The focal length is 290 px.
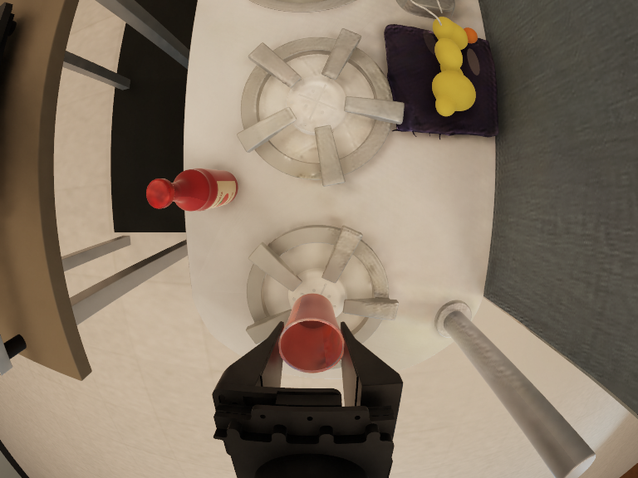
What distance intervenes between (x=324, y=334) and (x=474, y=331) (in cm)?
13.1

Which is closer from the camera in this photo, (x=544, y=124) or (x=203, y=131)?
(x=544, y=124)

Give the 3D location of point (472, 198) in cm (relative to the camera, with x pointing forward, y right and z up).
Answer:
(24.8, 14.5, 3.8)

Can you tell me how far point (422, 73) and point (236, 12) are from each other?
0.610 ft

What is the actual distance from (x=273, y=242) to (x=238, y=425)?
0.16 metres

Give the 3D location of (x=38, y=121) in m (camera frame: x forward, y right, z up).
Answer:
(0.142, -0.227, 0.095)

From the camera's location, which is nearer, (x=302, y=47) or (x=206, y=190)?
(x=206, y=190)

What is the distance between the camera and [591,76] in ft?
0.35

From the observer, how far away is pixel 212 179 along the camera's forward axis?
0.618ft

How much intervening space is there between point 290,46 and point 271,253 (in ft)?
0.59

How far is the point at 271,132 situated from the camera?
0.21m

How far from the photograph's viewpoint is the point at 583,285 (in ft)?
0.44

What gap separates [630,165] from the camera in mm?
91

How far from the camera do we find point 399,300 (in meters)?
0.27

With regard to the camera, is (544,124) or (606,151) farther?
(544,124)

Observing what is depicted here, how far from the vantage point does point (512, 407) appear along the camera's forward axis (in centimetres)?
13.4

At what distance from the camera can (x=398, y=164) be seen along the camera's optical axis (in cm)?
24.3
